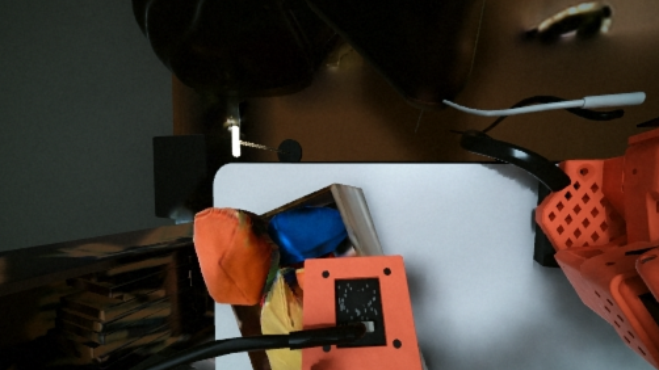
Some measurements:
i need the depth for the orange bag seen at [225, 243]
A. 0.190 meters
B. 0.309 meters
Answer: A
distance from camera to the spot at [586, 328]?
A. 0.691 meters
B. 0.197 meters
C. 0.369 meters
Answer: B
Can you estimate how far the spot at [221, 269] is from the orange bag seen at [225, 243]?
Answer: 0.027 meters
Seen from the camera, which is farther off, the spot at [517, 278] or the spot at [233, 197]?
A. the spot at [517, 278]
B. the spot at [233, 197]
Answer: B
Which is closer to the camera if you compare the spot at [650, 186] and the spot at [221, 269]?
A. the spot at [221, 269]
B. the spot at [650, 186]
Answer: B
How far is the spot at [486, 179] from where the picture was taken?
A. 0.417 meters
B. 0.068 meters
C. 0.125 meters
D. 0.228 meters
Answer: D
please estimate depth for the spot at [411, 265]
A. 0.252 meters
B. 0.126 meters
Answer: A
